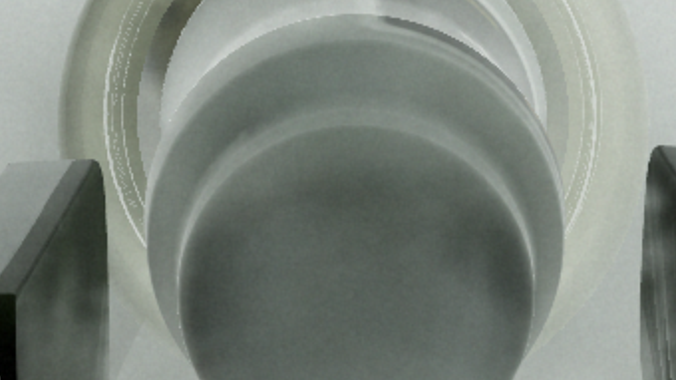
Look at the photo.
Question: Could you estimate how far the small gray container at column 287, row 102 is from the camera?
Answer: around 15.1 cm

Question: Can you measure the small gray container at column 287, row 102 to the spot at column 329, row 58?
Answer: around 0.6 cm

Question: dist the spot at column 504, row 377 to the spot at column 68, row 199?
Answer: around 3.9 cm

Question: How far away from the viewer does the spot at column 52, row 289 sit?
Answer: around 11.9 cm

Question: What's the distance from my viewpoint to the spot at column 454, row 172?
Answer: around 14.2 cm

Question: Which one is closer up, the spot at column 68, row 199 or the spot at column 535, row 247?
Answer: the spot at column 68, row 199

Question: Less than 30 cm from the camera: is that where the spot at column 502, row 297 is? True or false?
Answer: true

